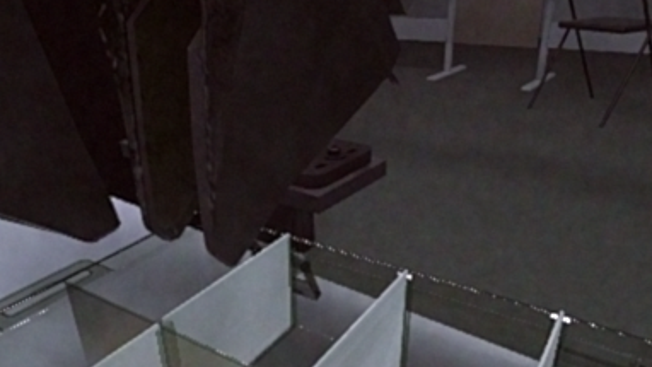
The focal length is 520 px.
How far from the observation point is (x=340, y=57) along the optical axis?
0.14 m

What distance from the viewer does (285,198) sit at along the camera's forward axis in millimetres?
338

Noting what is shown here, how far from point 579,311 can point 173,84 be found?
1315 mm

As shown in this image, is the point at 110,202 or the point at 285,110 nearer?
the point at 285,110

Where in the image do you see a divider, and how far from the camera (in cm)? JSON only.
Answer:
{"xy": [250, 294], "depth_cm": 17.9}

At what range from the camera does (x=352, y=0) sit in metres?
0.14

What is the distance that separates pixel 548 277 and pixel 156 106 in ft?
4.66

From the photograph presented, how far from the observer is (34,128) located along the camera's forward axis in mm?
144

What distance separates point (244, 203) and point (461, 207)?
5.699 ft

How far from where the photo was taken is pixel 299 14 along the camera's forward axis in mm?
127

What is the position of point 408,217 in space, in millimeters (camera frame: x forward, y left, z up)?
(1744, -275, -117)

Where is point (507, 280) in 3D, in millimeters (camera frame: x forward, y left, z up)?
(1374, -480, -260)

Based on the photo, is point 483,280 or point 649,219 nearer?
point 483,280

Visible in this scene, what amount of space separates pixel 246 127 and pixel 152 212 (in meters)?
0.04

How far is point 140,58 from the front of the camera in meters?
0.14

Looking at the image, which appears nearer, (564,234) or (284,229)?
(284,229)

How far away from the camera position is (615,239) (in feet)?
5.15

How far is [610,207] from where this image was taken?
1.78 metres
